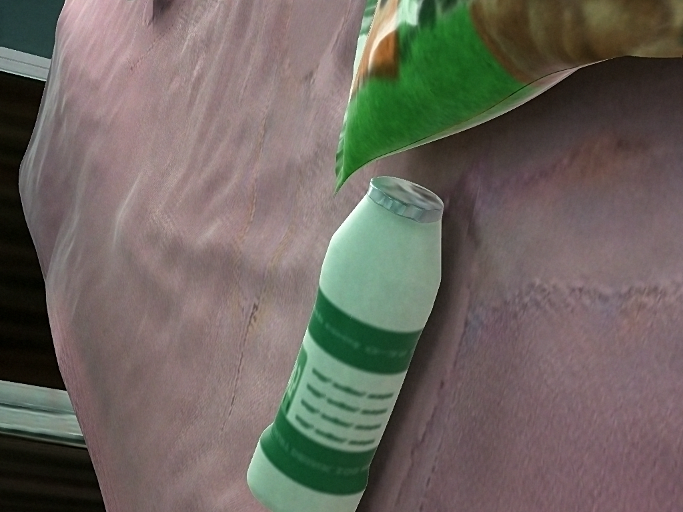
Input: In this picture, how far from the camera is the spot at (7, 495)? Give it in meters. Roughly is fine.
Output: 0.80
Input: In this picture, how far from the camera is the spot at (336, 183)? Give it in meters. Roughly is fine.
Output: 0.44
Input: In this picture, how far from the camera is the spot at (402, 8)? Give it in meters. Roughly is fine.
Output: 0.36
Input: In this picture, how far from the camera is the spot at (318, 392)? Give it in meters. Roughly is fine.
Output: 0.39
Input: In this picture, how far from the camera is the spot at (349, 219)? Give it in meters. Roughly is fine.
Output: 0.38
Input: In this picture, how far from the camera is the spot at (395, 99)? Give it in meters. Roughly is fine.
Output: 0.37
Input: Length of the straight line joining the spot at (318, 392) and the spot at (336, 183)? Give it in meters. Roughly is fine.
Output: 0.09
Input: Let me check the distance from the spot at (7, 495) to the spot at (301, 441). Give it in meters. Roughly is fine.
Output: 0.46
